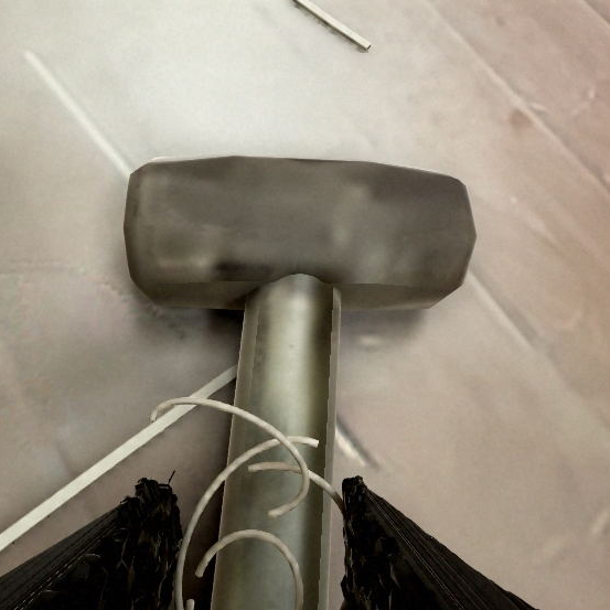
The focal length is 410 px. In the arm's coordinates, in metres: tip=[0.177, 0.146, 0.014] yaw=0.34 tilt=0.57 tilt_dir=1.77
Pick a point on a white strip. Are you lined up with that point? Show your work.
White strip: pixel (0, 544)
Spot straight below the gripper: (255, 500)
Offset right in the picture ≈ -0.069 m
Offset up in the picture ≈ -0.014 m
Picture right, in the arm's axes = (cos(yaw), sin(yaw)) = (cos(0.34), sin(0.34)) = (0.943, 0.333)
Picture up, in the arm's axes = (-sin(yaw), cos(yaw)) = (-0.333, 0.943)
Move = offset right × picture right + offset up × picture up = -0.069 × (0.943, 0.333) + (-0.014) × (-0.333, 0.943) = (-0.060, -0.036) m
Goal = tip + move = (0.177, 0.146) + (-0.060, -0.036) = (0.117, 0.110) m
Length of the move = √((-0.060)² + (-0.036)²) = 0.070 m
Lined up (within 0.02 m)? 0.070 ≥ 0.02, so no
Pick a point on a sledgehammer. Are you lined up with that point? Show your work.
Sledgehammer: pixel (335, 237)
Spot straight below the gripper: (255, 500)
Offset right in the picture ≈ 0.020 m
Offset up in the picture ≈ 0.064 m
Picture right, in the arm's axes = (cos(yaw), sin(yaw)) = (cos(0.34), sin(0.34)) = (0.943, 0.333)
Picture up, in the arm's axes = (-sin(yaw), cos(yaw)) = (-0.333, 0.943)
Move = offset right × picture right + offset up × picture up = 0.020 × (0.943, 0.333) + 0.064 × (-0.333, 0.943) = (-0.002, 0.067) m
Goal = tip + move = (0.177, 0.146) + (-0.002, 0.067) = (0.175, 0.213) m
Length of the move = √((-0.002)² + 0.067²) = 0.067 m
Lined up (within 0.02 m)? 0.067 ≥ 0.02, so no
